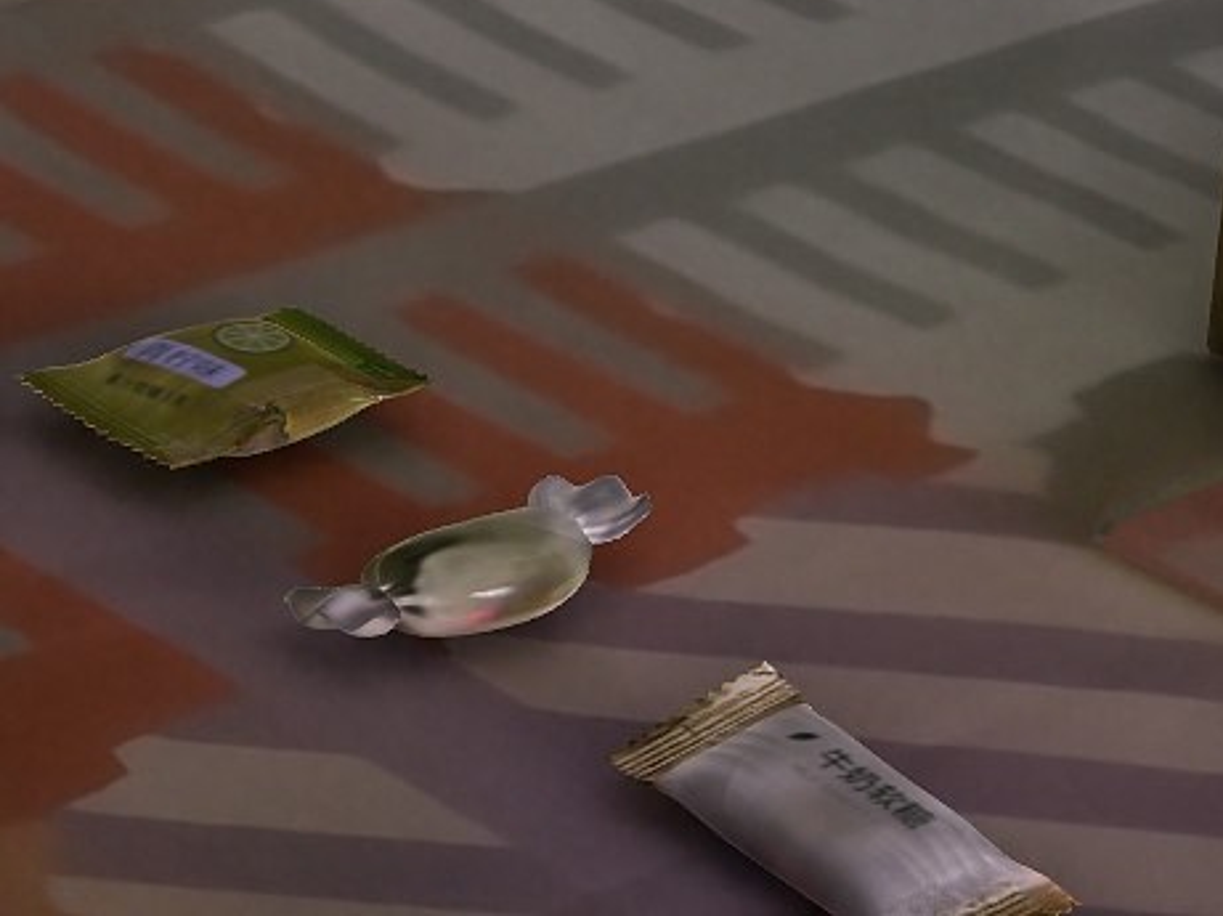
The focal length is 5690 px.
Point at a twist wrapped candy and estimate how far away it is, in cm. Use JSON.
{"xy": [423, 601], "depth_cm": 70.0}
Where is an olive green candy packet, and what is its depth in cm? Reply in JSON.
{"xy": [141, 381], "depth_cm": 74.7}
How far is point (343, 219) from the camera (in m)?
0.822
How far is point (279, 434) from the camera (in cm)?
74.5
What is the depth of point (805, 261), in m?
0.825
